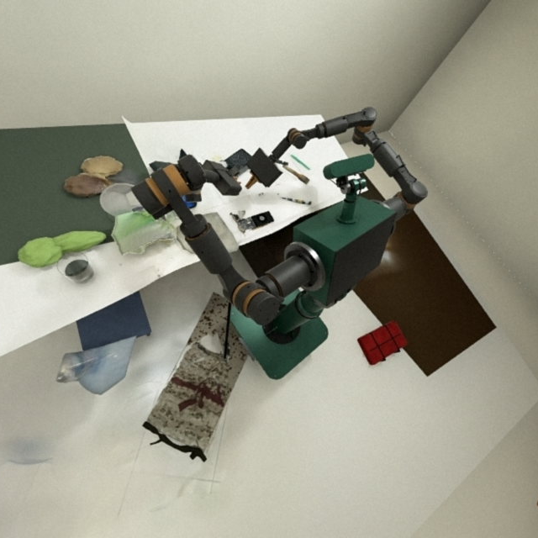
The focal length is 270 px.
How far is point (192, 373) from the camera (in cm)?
162.9
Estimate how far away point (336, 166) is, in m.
0.751
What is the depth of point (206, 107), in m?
1.593
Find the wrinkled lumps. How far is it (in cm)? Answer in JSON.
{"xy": [93, 173], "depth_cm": 107.8}
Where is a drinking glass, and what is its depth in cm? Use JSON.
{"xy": [75, 271], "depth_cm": 90.3}
